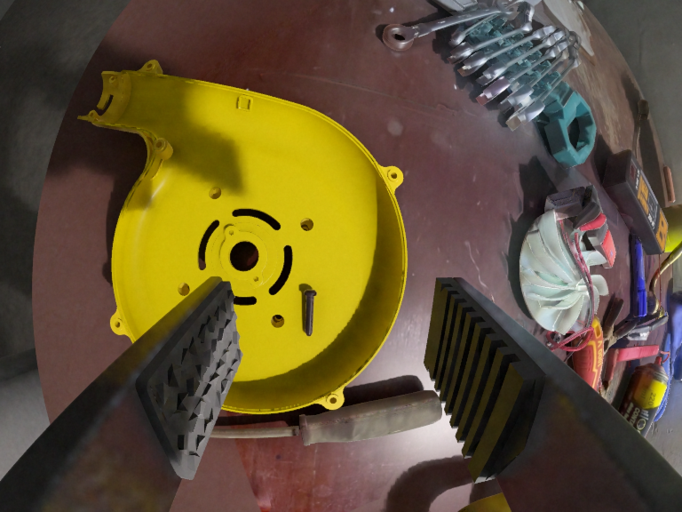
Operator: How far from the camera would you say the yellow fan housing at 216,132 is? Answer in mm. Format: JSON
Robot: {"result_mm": 153}
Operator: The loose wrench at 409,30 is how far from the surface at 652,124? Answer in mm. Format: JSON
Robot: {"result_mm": 542}
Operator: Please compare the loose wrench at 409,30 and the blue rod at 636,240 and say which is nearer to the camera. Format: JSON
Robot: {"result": "loose wrench"}
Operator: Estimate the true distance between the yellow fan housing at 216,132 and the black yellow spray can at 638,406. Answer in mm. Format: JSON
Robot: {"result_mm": 500}
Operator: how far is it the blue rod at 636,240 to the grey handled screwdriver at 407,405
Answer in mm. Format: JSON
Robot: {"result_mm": 345}
